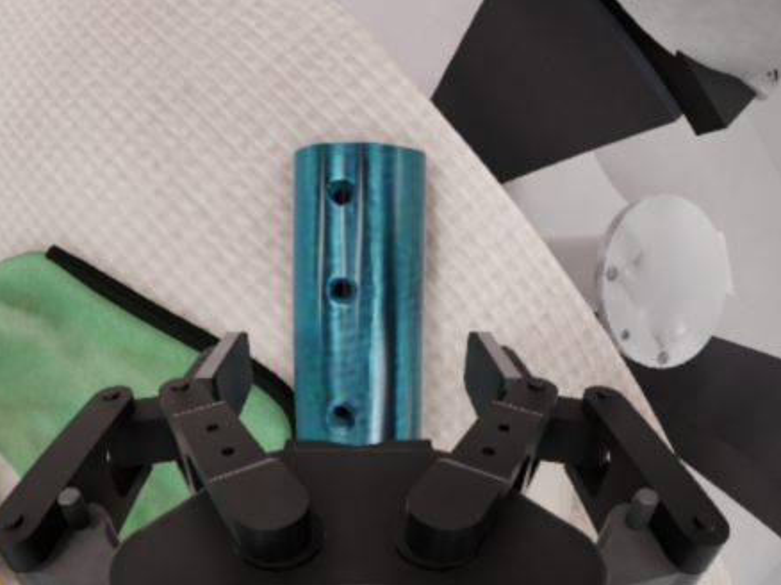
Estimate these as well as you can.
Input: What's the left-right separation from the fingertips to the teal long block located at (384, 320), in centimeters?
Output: right: 1 centimeter
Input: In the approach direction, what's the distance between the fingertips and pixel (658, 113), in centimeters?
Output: 9 centimeters
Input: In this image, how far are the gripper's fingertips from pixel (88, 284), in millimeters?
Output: 142 millimeters
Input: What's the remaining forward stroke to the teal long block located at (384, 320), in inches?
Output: 1 inch
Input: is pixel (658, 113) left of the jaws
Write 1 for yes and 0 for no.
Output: 0
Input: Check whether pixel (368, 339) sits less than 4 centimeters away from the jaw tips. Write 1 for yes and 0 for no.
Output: 1
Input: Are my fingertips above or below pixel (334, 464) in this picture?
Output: above
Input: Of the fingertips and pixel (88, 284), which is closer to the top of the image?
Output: pixel (88, 284)
